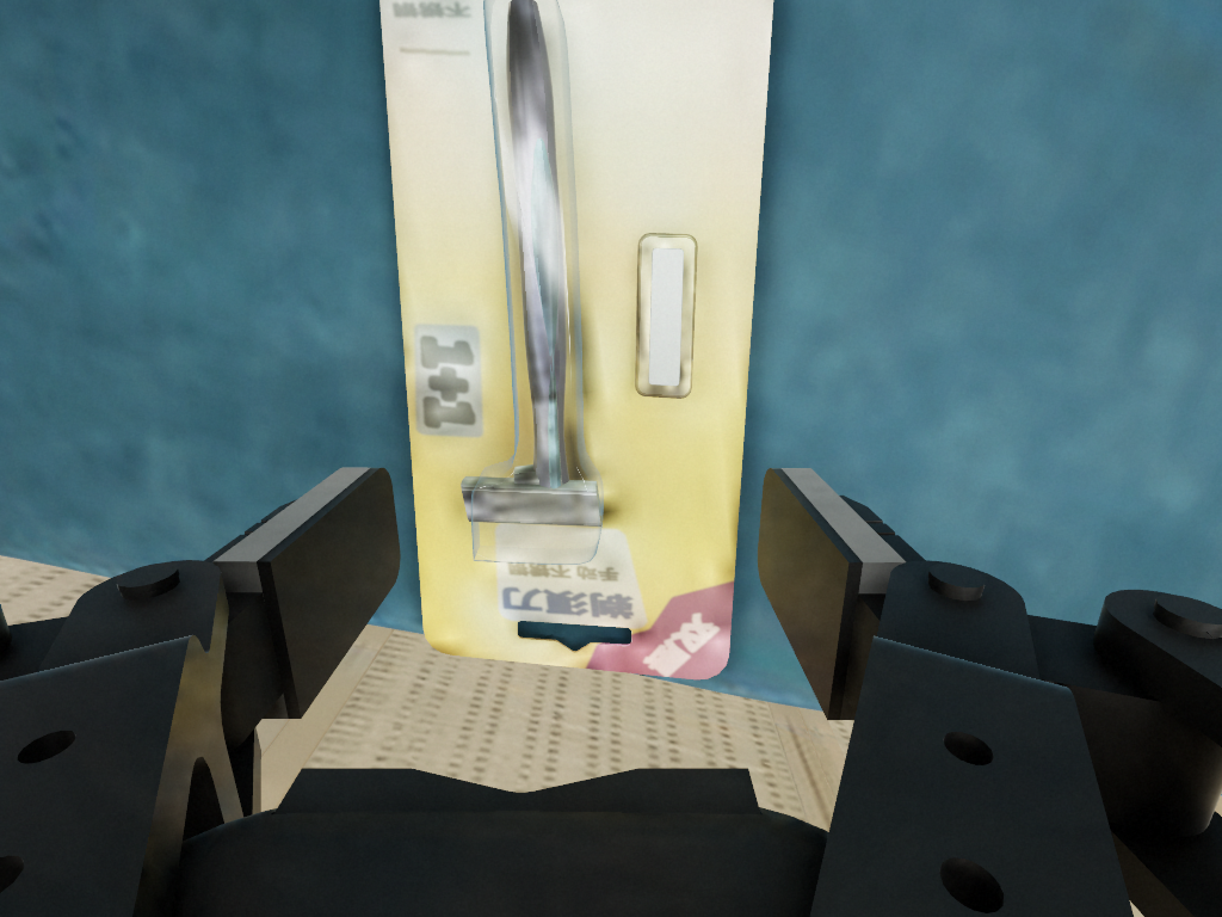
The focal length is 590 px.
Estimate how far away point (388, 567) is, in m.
0.10
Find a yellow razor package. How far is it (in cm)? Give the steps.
Position in the image: (605, 148)
Endpoints: (403, 339), (750, 339)
Span in the image = 750 - 403 = 347 px
Actual span ≈ 9.4 cm
Distance = focal length * actual span / span in the image = 590 * 9.4 / 347 = 16.0 cm
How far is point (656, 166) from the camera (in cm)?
14.9
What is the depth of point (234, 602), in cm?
6.7
